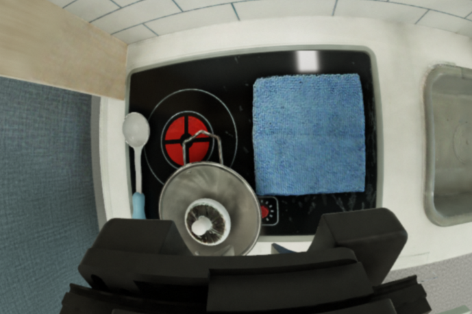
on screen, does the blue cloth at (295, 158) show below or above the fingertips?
above
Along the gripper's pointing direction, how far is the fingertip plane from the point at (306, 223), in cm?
approx. 5.1cm
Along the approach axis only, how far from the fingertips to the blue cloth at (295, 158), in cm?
approx. 7.4cm
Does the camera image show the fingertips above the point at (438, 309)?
yes
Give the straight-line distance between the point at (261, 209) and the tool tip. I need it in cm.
approx. 6.4cm
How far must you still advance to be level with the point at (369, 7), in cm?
approx. 11.6cm
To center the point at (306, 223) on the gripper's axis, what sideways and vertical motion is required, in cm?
right by 5.4cm and down by 2.8cm
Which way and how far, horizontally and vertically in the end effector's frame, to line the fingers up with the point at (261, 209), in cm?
right by 1.1cm and down by 1.7cm
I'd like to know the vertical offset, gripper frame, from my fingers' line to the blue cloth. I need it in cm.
up by 3.1cm
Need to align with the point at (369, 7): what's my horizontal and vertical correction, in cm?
right by 12.0cm and up by 17.7cm
